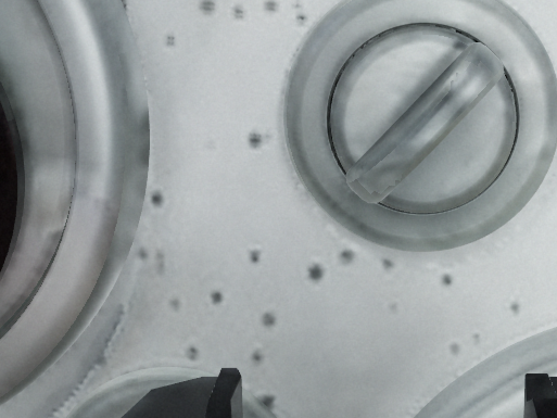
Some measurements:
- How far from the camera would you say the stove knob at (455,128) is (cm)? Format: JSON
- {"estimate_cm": 20.4}
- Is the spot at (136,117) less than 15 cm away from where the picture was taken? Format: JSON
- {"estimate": false}
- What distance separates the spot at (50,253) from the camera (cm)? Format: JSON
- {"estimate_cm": 22.4}
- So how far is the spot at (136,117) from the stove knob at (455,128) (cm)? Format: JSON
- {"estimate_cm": 6.1}
